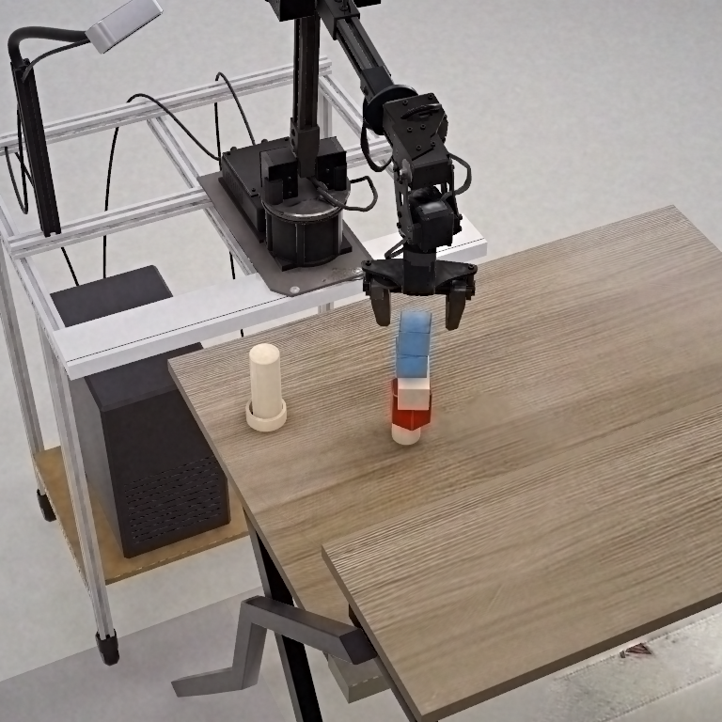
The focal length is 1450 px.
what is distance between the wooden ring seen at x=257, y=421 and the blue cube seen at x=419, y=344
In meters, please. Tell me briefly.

Just about 0.20 m.

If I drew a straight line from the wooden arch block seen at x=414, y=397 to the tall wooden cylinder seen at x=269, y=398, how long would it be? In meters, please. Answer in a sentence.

I'd say 0.15 m.

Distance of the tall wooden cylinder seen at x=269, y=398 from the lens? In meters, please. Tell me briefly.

1.42 m.

